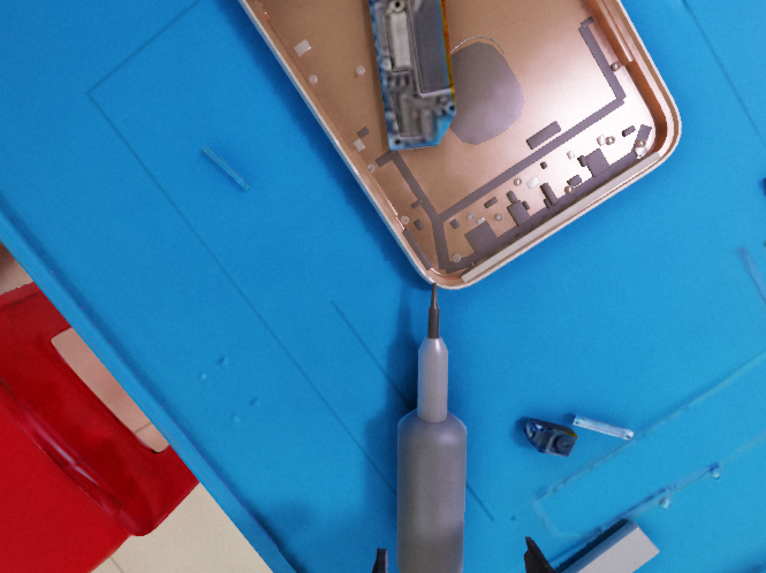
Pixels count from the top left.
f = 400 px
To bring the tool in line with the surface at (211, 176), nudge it left.
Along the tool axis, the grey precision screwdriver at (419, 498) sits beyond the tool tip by 0.7 centimeters.
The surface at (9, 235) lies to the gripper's left.
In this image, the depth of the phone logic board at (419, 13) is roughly 9.4 centimeters.
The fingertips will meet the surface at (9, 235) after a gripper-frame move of 11.4 centimeters left, 7.3 centimeters up and 1.6 centimeters forward.
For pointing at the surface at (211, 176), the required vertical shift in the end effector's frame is up.
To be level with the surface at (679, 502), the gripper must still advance 2.7 centimeters.
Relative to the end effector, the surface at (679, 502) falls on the right.
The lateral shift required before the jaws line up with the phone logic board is 0.7 centimeters left.
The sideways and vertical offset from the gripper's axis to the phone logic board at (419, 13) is 0.7 centimeters left and 12.5 centimeters up.
